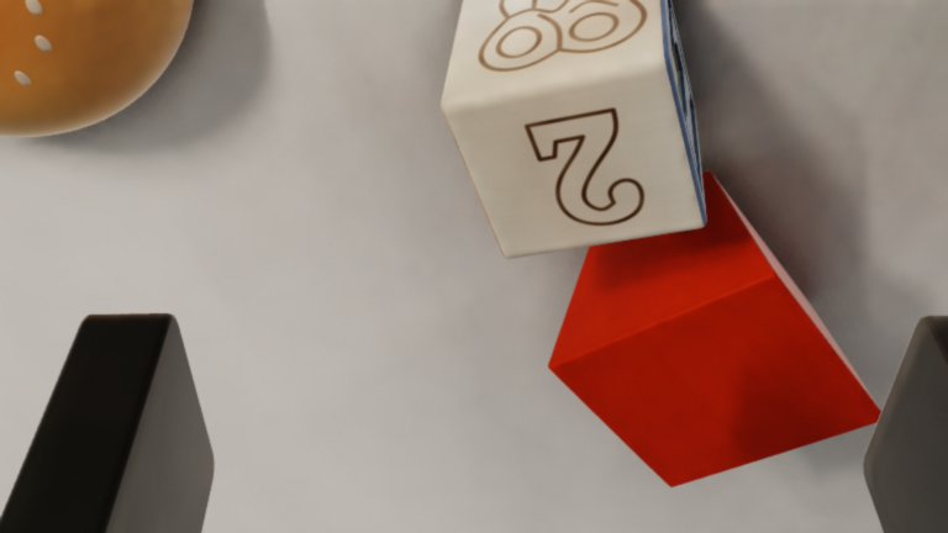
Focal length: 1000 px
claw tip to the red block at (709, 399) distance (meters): 0.082
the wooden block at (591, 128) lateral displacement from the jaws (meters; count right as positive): 0.010
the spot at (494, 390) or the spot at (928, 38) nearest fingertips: spot at (928, 38)
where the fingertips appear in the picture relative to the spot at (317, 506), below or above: above
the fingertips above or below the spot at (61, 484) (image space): above
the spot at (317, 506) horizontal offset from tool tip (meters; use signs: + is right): -0.047
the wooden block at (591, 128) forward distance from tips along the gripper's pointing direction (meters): 0.047
